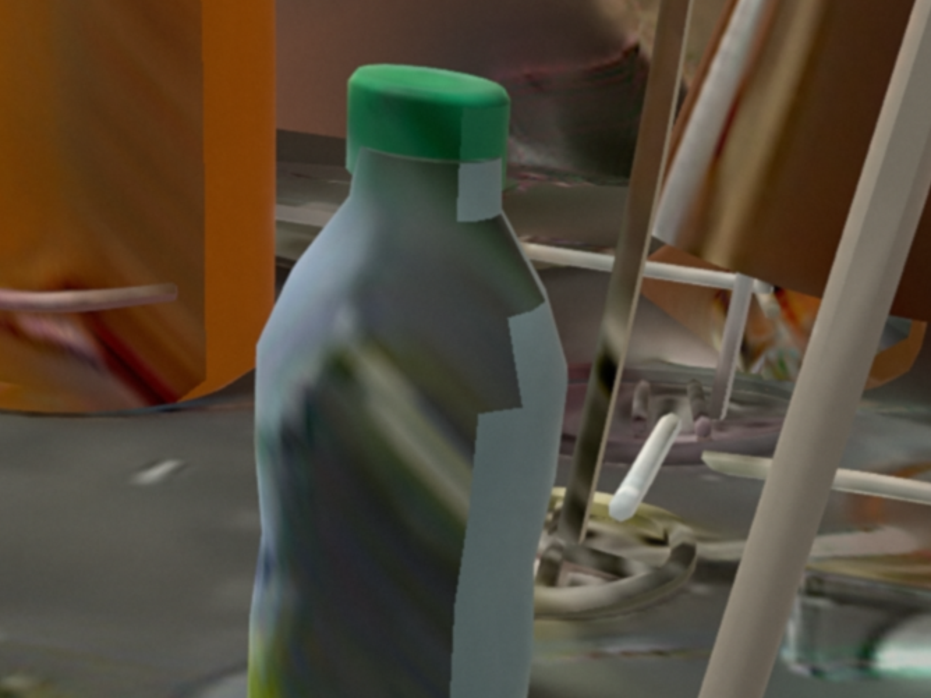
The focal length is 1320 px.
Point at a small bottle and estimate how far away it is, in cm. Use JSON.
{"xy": [374, 381], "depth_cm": 22.5}
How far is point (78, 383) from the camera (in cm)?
42.9
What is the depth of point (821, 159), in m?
0.314
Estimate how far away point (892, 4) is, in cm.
30.2
